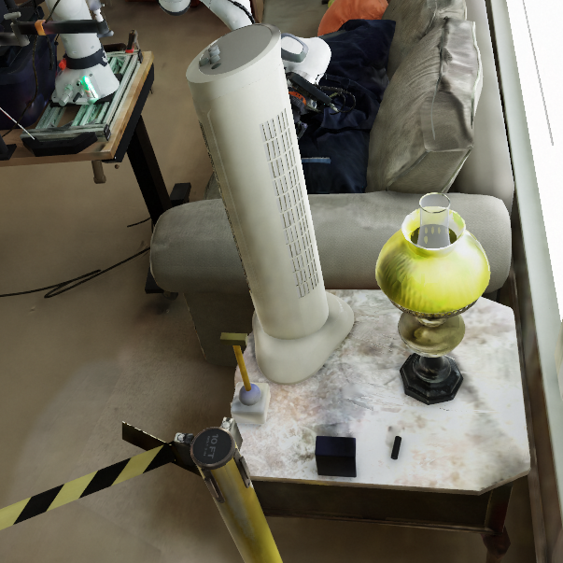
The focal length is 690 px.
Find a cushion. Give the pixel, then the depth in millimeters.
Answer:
(426,91), 1829 millimeters

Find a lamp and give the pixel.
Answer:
[418,379]

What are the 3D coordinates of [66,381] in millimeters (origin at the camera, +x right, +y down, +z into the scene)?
(-748, 348, 2404)

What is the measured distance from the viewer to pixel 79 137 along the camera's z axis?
2086 mm

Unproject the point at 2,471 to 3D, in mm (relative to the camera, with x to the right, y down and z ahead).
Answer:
(-884, 603, 2183)

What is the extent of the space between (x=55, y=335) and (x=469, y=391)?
163.8cm

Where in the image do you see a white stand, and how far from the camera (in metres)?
(254,410), 1.482 metres

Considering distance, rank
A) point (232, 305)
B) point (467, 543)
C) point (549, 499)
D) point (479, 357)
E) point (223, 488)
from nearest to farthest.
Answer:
point (223, 488), point (479, 357), point (549, 499), point (467, 543), point (232, 305)

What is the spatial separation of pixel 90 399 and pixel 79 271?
0.656m

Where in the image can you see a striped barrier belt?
(159, 459)

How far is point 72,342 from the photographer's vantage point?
99.55 inches

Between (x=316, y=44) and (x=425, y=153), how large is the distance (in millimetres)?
615

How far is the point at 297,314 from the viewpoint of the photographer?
5.017 feet

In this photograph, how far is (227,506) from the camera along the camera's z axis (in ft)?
3.390

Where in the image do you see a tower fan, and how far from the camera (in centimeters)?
(277, 197), 129.5 centimeters

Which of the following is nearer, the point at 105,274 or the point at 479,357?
the point at 479,357

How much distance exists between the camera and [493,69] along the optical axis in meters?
2.109

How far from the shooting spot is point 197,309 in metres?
2.130

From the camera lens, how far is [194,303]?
2111mm

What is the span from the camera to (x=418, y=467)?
139.7cm

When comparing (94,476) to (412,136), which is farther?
(412,136)

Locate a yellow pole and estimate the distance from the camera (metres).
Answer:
[212,456], 0.958 metres

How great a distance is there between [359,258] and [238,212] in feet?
1.523
